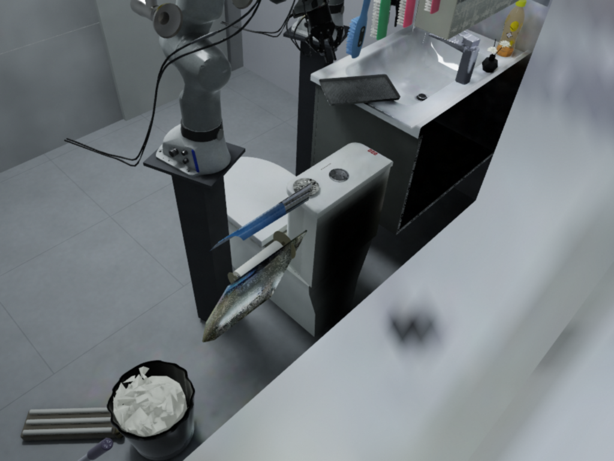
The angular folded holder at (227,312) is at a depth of 1.4 metres.
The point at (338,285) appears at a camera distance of 2.0 metres.
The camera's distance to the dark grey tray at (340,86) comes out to 1.9 metres.
